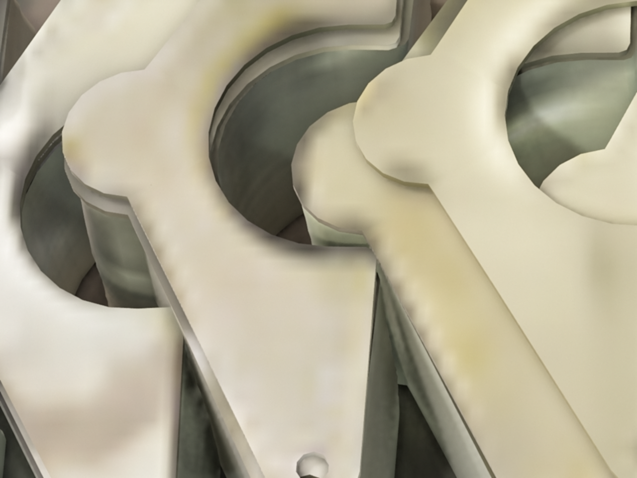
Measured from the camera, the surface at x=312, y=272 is 61.3 cm away.
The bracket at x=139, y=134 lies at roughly 64.0 cm from the camera.
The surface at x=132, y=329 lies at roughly 63.1 cm from the camera.
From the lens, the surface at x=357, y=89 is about 66.3 cm away.
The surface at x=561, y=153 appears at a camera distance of 66.3 cm.
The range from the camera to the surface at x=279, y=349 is 60.4 cm.
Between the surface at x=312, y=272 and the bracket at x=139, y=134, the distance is 6.1 cm.
